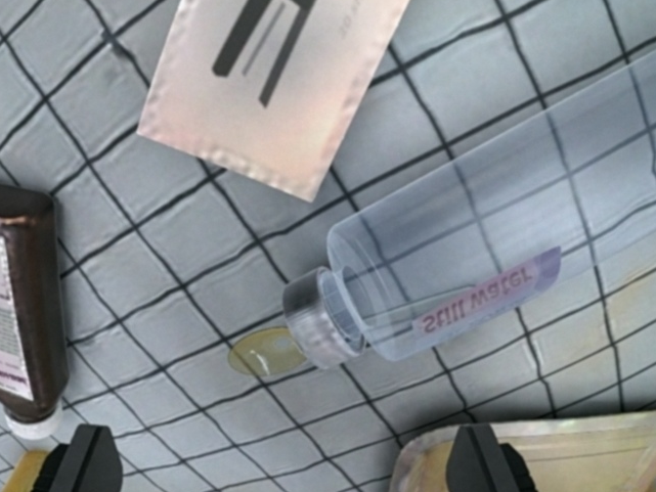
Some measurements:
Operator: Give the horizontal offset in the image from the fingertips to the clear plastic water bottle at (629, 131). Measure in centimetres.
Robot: 11.4 centimetres to the right
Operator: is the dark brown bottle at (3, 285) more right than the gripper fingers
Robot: no
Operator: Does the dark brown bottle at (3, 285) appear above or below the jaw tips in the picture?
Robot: above
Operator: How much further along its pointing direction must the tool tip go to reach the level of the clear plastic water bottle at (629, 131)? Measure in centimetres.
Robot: 4.9 centimetres
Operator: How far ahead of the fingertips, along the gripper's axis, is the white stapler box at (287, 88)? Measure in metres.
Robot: 0.058 metres
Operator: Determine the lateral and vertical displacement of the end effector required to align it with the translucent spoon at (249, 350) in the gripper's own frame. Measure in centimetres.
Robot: 1.9 centimetres to the left and 6.3 centimetres down
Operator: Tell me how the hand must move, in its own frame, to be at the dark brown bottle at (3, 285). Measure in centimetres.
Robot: 13.8 centimetres to the left, 1.2 centimetres down and 9.8 centimetres forward
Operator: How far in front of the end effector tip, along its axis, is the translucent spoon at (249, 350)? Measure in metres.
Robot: 0.122 metres
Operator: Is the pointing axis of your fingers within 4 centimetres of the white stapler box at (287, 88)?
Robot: no
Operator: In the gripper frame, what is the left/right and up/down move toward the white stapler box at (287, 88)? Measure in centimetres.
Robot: 0.1 centimetres to the right and 7.7 centimetres up
